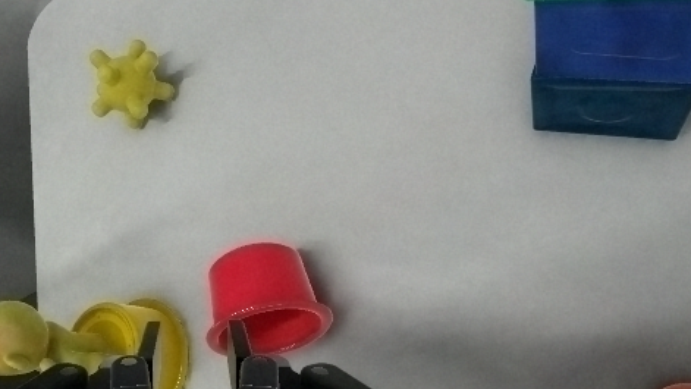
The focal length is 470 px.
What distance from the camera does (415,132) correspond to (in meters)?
0.31

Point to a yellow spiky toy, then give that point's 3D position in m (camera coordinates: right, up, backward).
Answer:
[125,93], at (-0.179, 0.083, -0.348)

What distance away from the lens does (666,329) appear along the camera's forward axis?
251mm

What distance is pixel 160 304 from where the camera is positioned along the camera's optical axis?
323mm

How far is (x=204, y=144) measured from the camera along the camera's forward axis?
36.1 cm

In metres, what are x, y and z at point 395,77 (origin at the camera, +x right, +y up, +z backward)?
(0.023, 0.075, -0.329)

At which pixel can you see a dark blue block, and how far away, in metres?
(666, 119), 0.257 metres

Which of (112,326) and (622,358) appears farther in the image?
(112,326)

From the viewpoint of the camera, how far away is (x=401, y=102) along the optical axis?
32.2 centimetres

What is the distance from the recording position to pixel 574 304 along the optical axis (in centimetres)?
26.2

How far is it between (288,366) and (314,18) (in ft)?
0.92

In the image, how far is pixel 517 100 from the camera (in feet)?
0.99

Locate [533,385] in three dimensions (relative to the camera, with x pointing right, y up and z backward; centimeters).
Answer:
(7.7, -8.8, -25.4)

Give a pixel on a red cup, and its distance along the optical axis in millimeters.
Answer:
(239, 281), 245 millimeters

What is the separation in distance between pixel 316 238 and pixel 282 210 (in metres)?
0.03

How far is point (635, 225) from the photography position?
267 mm

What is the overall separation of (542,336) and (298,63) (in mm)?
226

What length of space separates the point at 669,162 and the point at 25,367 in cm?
32.8

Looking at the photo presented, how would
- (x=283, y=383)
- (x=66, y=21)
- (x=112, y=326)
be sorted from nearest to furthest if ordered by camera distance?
(x=283, y=383) < (x=112, y=326) < (x=66, y=21)

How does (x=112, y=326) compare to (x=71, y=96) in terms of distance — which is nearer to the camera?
(x=112, y=326)
